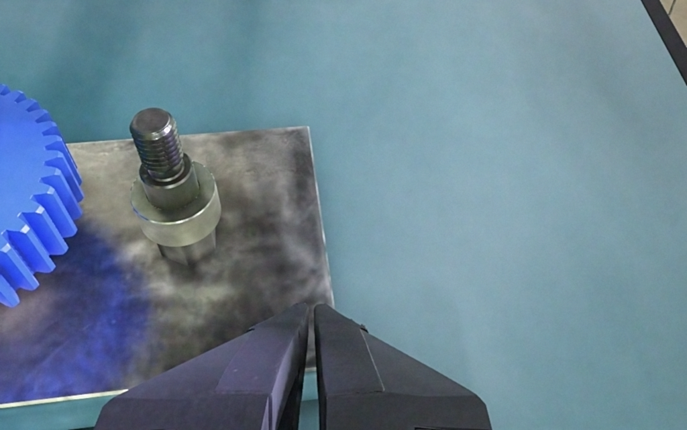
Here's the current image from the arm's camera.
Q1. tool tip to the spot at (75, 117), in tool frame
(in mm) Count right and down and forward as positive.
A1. [-109, -27, 129]

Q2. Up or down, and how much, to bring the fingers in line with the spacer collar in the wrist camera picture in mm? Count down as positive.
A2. -23

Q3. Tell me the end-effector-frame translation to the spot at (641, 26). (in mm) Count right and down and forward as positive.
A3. [175, -59, 195]

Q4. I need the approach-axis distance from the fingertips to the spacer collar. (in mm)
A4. 19

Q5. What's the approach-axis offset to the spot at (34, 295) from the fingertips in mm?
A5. 25

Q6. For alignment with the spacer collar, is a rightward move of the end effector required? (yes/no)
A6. no

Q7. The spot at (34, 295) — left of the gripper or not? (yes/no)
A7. yes

